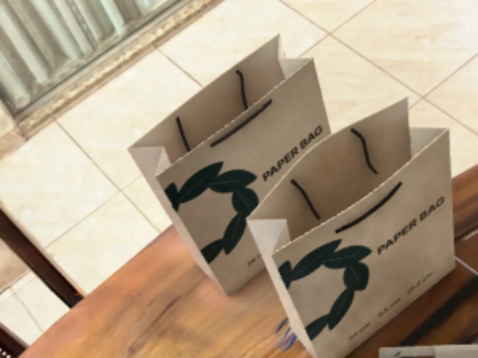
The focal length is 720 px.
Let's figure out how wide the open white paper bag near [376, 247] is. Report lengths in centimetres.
I'd say 26.9 centimetres.
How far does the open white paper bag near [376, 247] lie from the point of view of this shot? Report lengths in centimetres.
84.6 centimetres.
